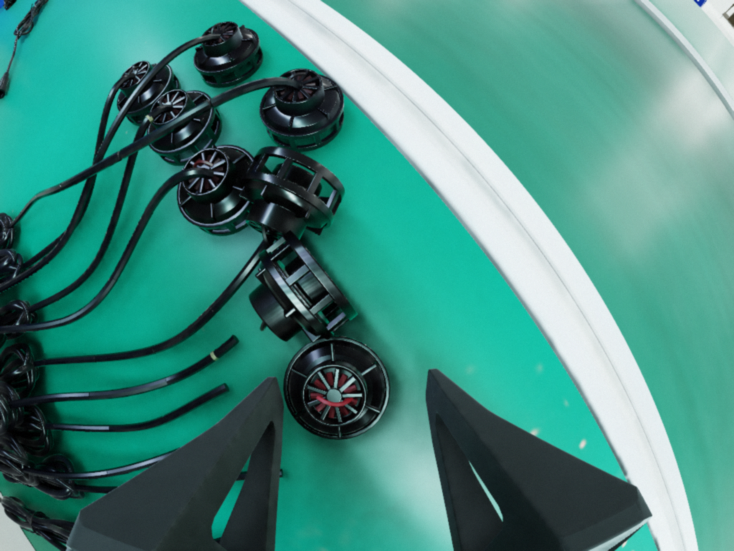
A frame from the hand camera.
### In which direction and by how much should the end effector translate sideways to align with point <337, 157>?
left by 0.5 centimetres

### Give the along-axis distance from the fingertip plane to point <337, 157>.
7.5 centimetres

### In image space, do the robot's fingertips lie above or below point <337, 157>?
below

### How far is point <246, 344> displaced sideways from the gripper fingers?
left by 4.4 centimetres

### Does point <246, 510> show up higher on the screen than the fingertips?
no

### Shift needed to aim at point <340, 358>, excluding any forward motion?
left by 0.4 centimetres, up by 0.5 centimetres

